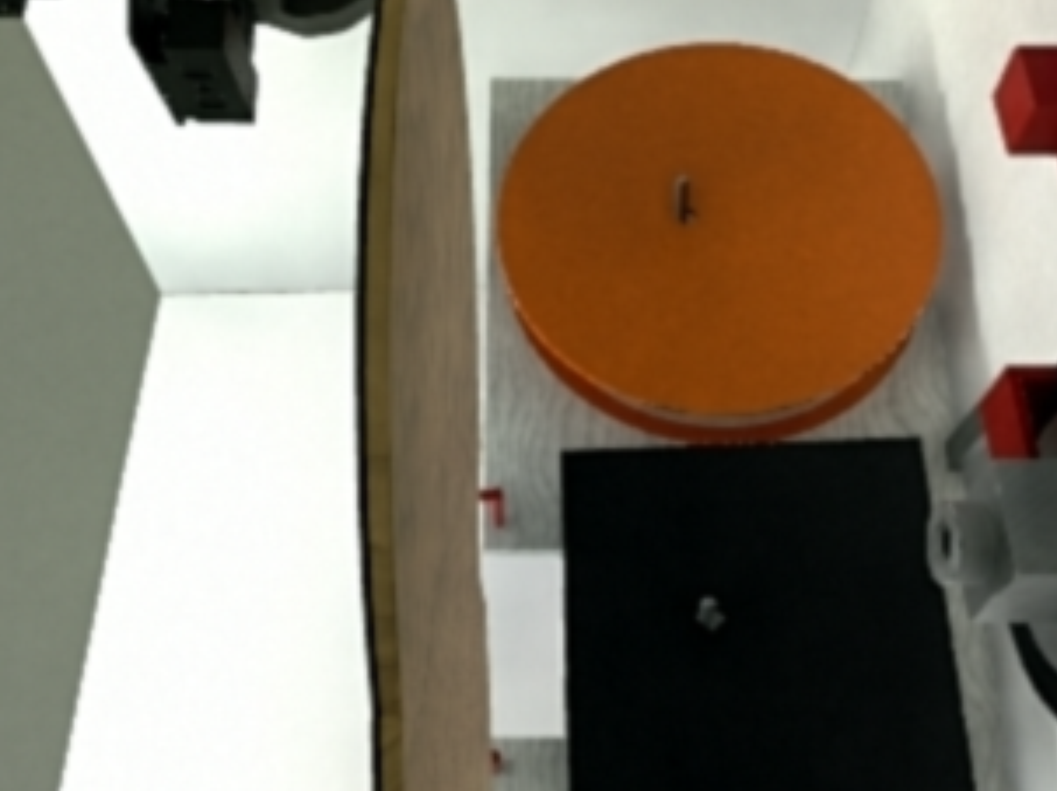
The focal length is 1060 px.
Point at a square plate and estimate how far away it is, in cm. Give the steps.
Pixel: (869, 631)
Endpoints: (563, 636), (951, 621)
Size in the image = sqrt((951 - 563)^2 + (636 - 621)^2) = 388 px
True size ≈ 14.1 cm
Distance = focal length * true size / size in the image = 1060 * 14.1 / 388 = 38.5 cm
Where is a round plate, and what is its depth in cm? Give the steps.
Pixel: (757, 145)
Endpoints: (497, 229), (940, 229)
Size in the image = 940 - 497 = 443 px
True size ≈ 18.7 cm
Distance = focal length * true size / size in the image = 1060 * 18.7 / 443 = 44.7 cm
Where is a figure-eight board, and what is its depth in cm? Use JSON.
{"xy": [397, 187], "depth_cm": 9.4}
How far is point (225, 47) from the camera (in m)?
0.291
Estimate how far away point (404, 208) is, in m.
0.099
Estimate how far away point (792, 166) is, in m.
0.462
